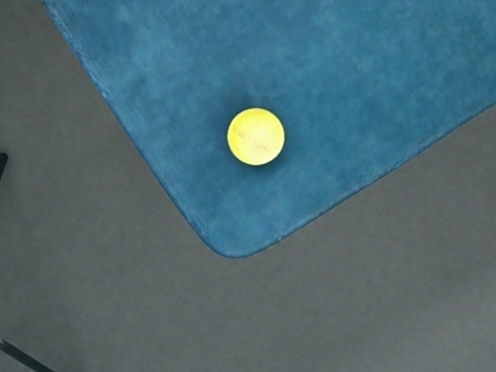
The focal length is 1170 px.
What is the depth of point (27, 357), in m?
1.80
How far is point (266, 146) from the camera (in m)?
1.28
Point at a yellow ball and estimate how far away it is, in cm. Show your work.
Position in the image: (260, 133)
Opposite edges: (235, 116), (275, 156)
Size in pixels = √((275 − 235)² + (156 − 116)²) = 57 px
Physical size ≈ 6.3 cm
Depth = focal length × physical size ÷ size in pixels = 1170 × 6.3 ÷ 57 = 129.3 cm
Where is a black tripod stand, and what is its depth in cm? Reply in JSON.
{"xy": [46, 371], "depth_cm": 186.0}
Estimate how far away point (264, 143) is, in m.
1.28
